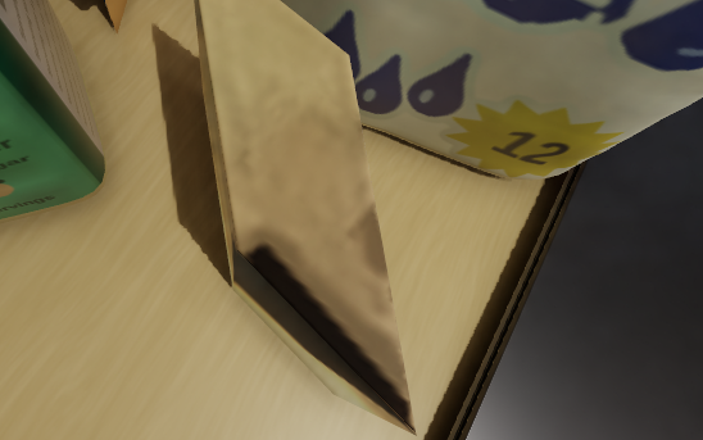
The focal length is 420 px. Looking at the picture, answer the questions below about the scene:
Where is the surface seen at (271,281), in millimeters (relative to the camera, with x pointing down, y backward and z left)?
(16, -105, 21)

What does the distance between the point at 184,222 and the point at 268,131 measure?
96mm

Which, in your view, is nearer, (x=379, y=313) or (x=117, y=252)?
(x=379, y=313)

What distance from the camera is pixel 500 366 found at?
194 mm

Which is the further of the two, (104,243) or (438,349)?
(438,349)

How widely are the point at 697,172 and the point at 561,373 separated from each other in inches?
6.06

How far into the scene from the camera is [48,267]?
0.555ft

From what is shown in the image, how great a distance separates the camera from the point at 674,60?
0.15 metres

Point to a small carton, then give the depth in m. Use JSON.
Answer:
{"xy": [312, 176], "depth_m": 0.117}

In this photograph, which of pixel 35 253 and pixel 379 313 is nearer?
pixel 379 313

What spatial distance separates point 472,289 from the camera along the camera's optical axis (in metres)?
0.22

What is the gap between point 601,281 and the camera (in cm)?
22.3

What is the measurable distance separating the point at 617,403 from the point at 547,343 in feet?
0.15

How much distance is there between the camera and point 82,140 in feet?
0.50

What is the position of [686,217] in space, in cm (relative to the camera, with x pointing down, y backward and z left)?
(0.0, -25.1, -18.5)

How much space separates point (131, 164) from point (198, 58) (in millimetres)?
67

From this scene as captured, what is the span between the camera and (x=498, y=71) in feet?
0.56

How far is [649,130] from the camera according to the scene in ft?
0.86
